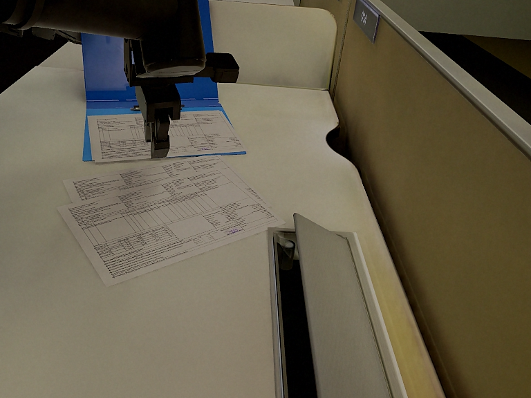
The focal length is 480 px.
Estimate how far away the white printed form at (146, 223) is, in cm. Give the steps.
True span ≈ 29.4 cm
Edge pixels: (81, 247), (245, 188)
Apparent span = √((245 − 81)² + (247 − 188)²) = 174 px
Distance from the camera = focal length × true span / apparent span = 480 × 29.4 / 174 = 81.1 cm
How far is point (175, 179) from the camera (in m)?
0.862
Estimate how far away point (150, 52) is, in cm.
57.8
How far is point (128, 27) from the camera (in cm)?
53.3
